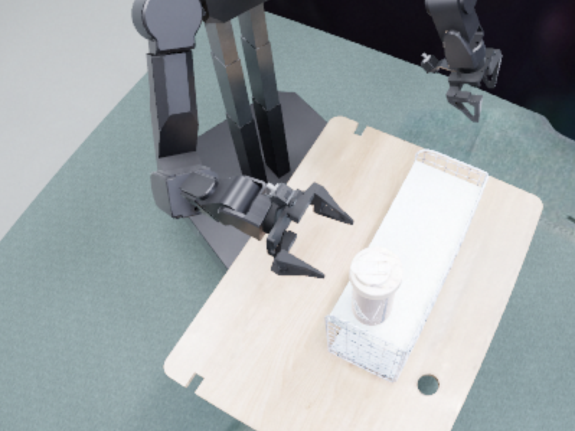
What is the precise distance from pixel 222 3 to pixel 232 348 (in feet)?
2.36

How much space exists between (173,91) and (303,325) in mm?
562

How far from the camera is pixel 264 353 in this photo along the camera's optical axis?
1165mm

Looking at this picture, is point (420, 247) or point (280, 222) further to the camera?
point (420, 247)

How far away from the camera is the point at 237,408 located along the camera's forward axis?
1110 mm

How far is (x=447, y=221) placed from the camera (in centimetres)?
105.1

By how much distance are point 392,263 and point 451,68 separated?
406mm

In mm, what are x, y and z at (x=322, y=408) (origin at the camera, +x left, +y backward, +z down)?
(-69, -1096, 399)

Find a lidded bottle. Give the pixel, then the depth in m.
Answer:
(372, 278), 0.816 m

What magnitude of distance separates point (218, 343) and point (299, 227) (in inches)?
13.17

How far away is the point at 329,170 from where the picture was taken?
1.38 m

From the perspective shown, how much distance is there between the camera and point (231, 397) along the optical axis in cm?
112.3

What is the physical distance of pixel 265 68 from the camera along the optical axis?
4.729 feet

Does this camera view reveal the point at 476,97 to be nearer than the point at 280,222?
No

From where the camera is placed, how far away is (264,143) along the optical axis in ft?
5.84

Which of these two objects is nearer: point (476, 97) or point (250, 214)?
point (250, 214)

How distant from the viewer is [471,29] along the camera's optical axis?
0.89m

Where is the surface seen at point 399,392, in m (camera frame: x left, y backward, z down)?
(-0.230, -1.096, 0.370)
